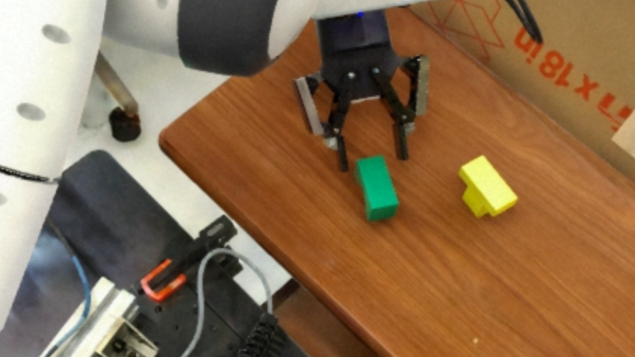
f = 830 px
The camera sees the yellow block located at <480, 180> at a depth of 86 cm.
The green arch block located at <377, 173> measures 3 cm across.
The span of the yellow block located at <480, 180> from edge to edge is 3 cm.
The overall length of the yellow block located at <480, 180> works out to 6 cm.
